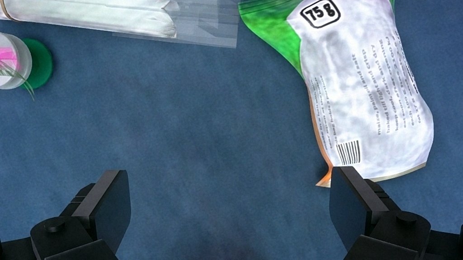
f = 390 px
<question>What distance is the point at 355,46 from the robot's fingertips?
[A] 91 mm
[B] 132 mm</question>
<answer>[B]</answer>
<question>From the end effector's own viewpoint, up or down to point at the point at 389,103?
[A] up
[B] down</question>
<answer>[A]</answer>
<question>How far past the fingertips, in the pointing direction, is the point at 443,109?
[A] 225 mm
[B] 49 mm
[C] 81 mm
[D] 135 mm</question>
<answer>[D]</answer>
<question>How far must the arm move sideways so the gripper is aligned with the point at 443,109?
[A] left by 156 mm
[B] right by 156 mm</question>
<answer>[B]</answer>
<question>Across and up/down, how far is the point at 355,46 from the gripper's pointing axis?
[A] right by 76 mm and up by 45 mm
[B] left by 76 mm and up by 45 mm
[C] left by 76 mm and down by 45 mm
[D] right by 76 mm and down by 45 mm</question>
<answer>[A]</answer>
